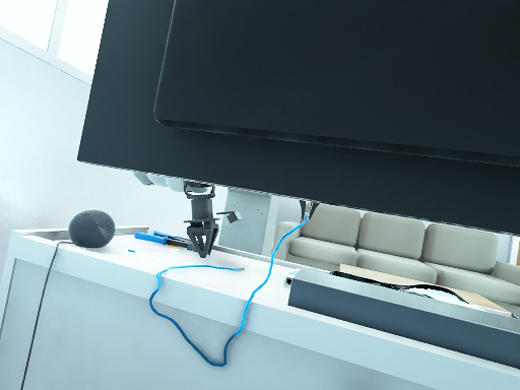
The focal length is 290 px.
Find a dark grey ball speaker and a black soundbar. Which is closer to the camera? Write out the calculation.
Dark grey ball speaker: at (85, 224), depth: about 66.1 cm
Black soundbar: at (485, 344), depth: about 41.0 cm
Comparison: 41.0 < 66.1
Closer to the camera: black soundbar
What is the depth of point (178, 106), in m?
0.388
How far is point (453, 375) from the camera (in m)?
0.390
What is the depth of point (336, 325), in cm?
43.5
